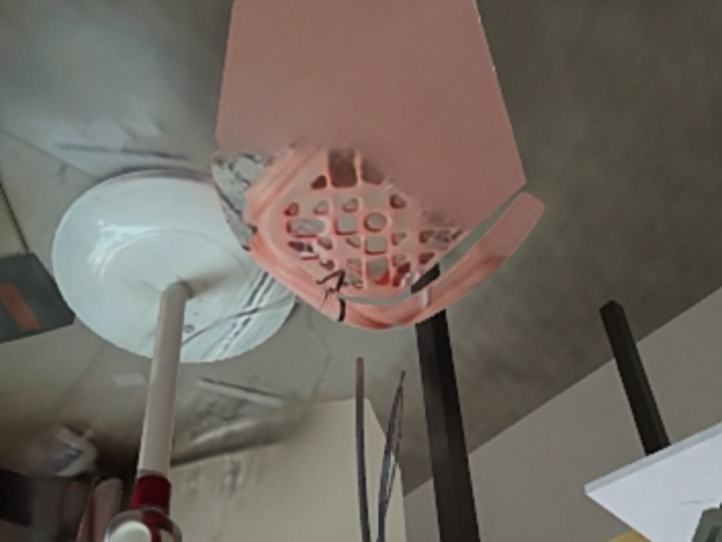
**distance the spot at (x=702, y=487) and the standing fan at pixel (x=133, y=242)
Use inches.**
Roughly 34.4 inches

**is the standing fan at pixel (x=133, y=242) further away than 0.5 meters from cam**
Yes

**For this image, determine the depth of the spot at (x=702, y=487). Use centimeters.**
Roughly 36.6 centimeters

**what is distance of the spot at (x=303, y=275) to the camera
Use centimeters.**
Roughly 83.0 centimeters

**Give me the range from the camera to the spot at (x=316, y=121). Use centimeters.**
Roughly 73.2 centimeters

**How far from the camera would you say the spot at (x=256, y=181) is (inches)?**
Roughly 30.3 inches

